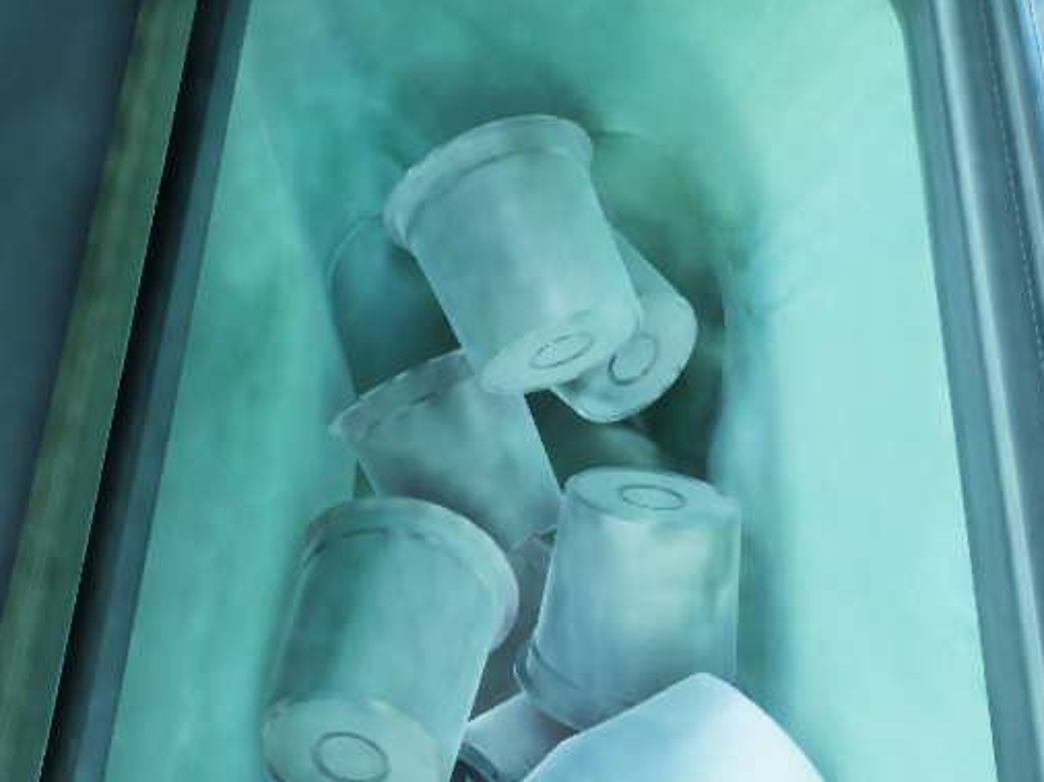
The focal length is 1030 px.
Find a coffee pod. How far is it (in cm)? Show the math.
Location: (368, 644)
Endpoints: (285, 637), (478, 682)
Size in the image = sqrt((478 - 285)^2 + (682 - 637)^2) = 198 px
True size: about 3.9 cm
Distance = focal length * true size / size in the image = 1030 * 3.9 / 198 = 20.3 cm
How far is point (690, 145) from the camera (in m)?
0.244
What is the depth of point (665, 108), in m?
0.233
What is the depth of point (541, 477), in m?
0.231
